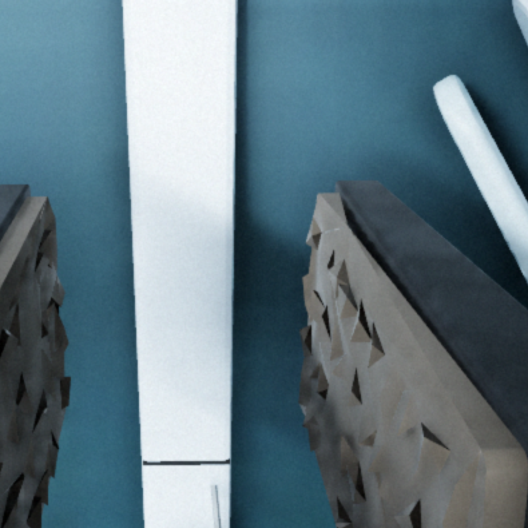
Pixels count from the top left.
Can you tell how far the white bar at (198, 106) is from the camera?
Answer:
9.5 cm
Can you tell how far the pale stick at (476, 155) is from the camera?
Answer:
8.8 cm
Can you tell how far the surface at (302, 501) is from the camera?
Answer:
12.6 cm
Can you tell how far the surface at (179, 143) is from the camera?
Answer:
9.7 cm
Can you tell how far the surface at (110, 39) is from the camera?
Answer:
9.6 cm
how far left-right is the pale stick at (476, 155) relative to the hand
Answer:
right by 3.3 cm
